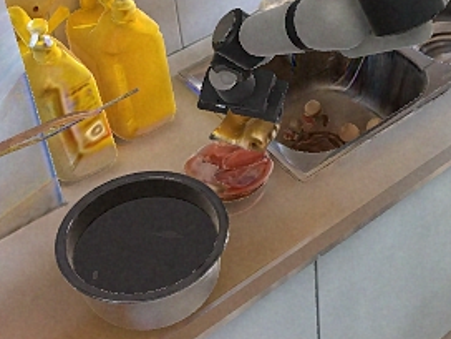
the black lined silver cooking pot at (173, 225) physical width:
0.8 feet.
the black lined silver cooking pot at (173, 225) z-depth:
4.5 feet.
